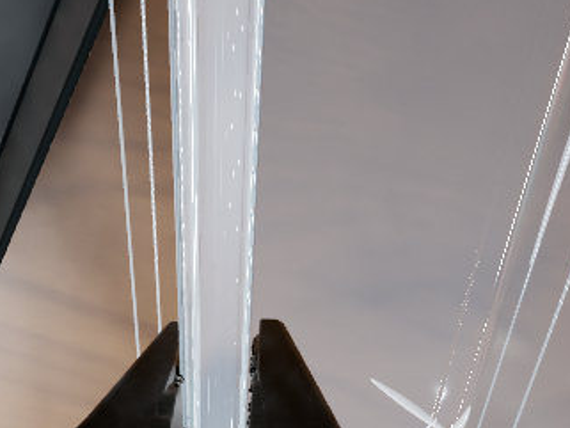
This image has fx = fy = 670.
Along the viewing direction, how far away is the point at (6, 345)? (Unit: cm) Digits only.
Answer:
25.7
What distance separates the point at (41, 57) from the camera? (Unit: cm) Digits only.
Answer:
19.1
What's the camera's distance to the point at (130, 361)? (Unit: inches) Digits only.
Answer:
10.8
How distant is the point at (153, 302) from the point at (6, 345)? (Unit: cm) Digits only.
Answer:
6.2
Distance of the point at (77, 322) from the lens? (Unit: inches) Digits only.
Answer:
10.1
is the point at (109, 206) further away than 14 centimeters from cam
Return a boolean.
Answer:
true
